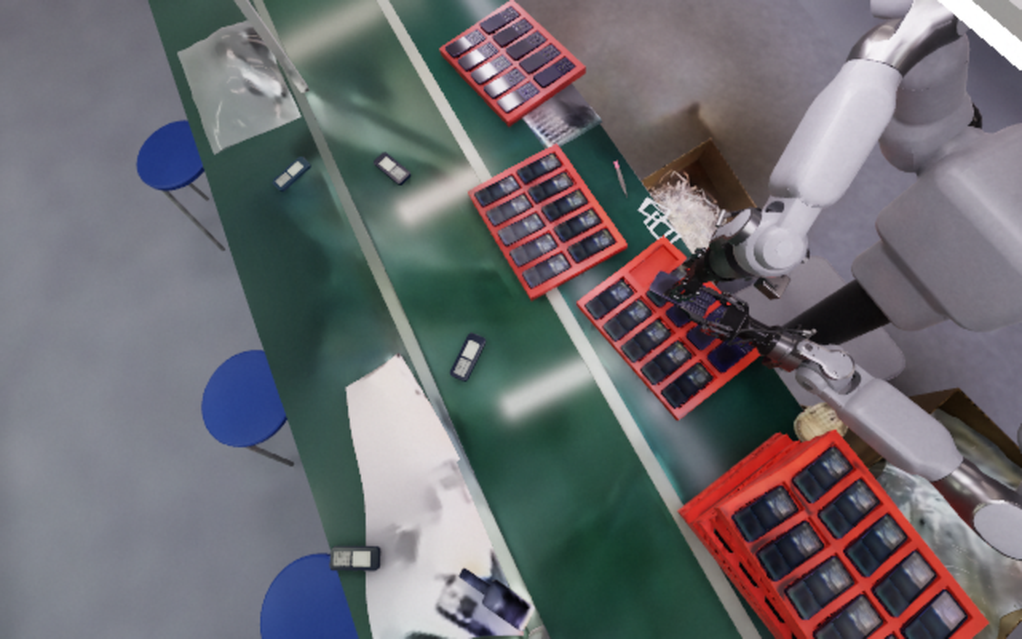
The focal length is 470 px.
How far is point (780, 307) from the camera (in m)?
1.630
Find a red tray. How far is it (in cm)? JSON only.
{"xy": [979, 623], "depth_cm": 82.6}
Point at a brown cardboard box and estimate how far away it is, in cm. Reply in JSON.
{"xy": [1006, 446], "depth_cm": 121.9}
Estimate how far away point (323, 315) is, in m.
1.332
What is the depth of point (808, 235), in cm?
195.1
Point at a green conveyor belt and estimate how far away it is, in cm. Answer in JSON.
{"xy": [534, 454], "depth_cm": 116.0}
